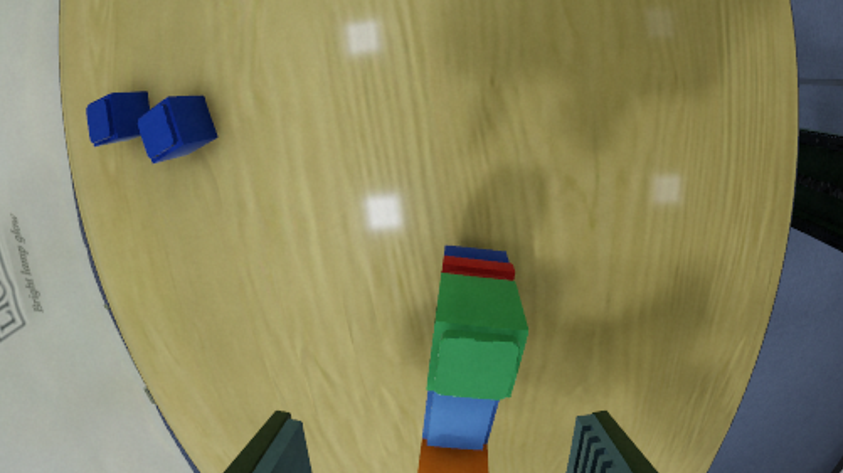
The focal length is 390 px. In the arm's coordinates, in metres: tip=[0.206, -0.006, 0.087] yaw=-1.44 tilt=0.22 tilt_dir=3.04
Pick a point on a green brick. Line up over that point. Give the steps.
Green brick: at (470, 347)
Going straight down, the gripper lands at: (450, 327)
Gap right in the image ≈ 0.006 m
Gap up in the image ≈ -0.005 m
Image right, in the arm's axes = (cos(yaw), sin(yaw)) = (cos(-1.44), sin(-1.44)) = (0.130, -0.991)
Image up, in the arm's axes = (-sin(yaw), cos(yaw)) = (0.991, 0.130)
Move = gap right × image right + gap up × image up = 0.006 × (0.130, -0.991) + (-0.005) × (0.991, 0.130) = (-0.004, -0.007) m
Goal = tip + move = (0.206, -0.006) + (-0.004, -0.007) = (0.202, -0.013) m
Distance to move = √((-0.004)² + (-0.007)²) = 0.008 m
Lined up to begin with (within 0.02 m)? 0.008 < 0.02, so yes
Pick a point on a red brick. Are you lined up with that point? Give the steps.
Red brick: at (488, 271)
Going straight down, the gripper lands at: (450, 327)
Gap right in the image ≈ 0.015 m
Gap up in the image ≈ 0.001 m
Image right, in the arm's axes = (cos(yaw), sin(yaw)) = (cos(-1.44), sin(-1.44)) = (0.130, -0.991)
Image up, in the arm's axes = (-sin(yaw), cos(yaw)) = (0.991, 0.130)
Move = gap right × image right + gap up × image up = 0.015 × (0.130, -0.991) + 0.001 × (0.991, 0.130) = (0.003, -0.015) m
Goal = tip + move = (0.206, -0.006) + (0.003, -0.015) = (0.209, -0.021) m
Distance to move = √(0.003² + (-0.015)²) = 0.015 m
Lined up (within 0.02 m)? 0.015 < 0.02, so yes
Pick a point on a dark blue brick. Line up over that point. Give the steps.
Dark blue brick: at (187, 125)
Going straight down, the gripper lands at: (450, 327)
Gap right in the image ≈ -0.165 m
Gap up in the image ≈ 0.067 m
Image right, in the arm's axes = (cos(yaw), sin(yaw)) = (cos(-1.44), sin(-1.44)) = (0.130, -0.991)
Image up, in the arm's axes = (-sin(yaw), cos(yaw)) = (0.991, 0.130)
Move = gap right × image right + gap up × image up = -0.165 × (0.130, -0.991) + 0.067 × (0.991, 0.130) = (0.045, 0.172) m
Goal = tip + move = (0.206, -0.006) + (0.045, 0.172) = (0.251, 0.166) m
Distance to move = √(0.045² + 0.172²) = 0.178 m
Lined up to begin with (within 0.02 m)? 0.178 ≥ 0.02, so no
